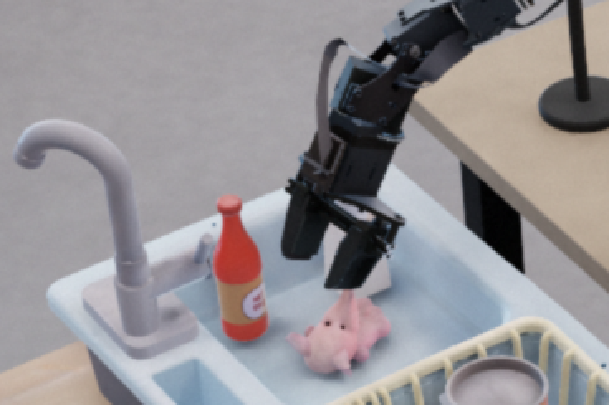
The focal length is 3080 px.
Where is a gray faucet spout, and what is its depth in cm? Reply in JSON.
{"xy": [48, 133], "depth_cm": 197.2}
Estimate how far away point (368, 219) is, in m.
2.125
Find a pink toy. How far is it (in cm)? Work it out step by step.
Position in the image: (341, 319)
Edge pixels: (324, 314), (365, 361)
Apparent span = √((365 − 324)² + (361 − 314)²) = 62 px
Real span ≈ 4.3 cm
Depth = focal length × real span ÷ apparent span = 3080 × 4.3 ÷ 62 = 213.6 cm
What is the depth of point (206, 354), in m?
2.027
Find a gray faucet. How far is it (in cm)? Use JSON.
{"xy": [123, 311], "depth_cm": 202.5}
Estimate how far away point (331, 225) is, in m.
2.128
